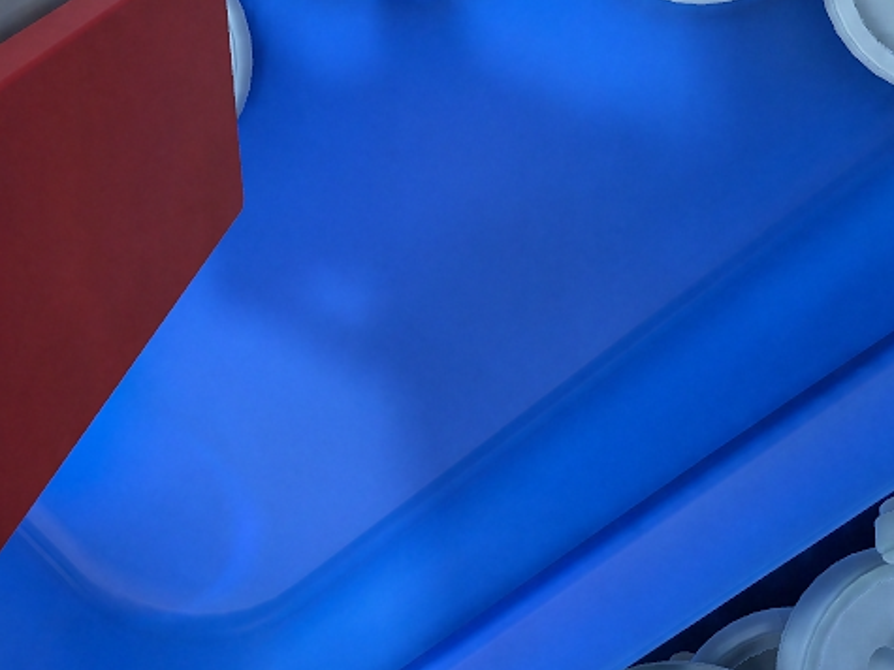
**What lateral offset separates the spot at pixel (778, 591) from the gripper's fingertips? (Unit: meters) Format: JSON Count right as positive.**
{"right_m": 0.02}

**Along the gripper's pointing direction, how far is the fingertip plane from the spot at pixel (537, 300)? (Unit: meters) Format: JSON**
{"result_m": 0.06}

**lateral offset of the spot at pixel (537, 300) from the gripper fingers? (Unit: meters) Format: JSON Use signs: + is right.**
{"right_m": -0.01}

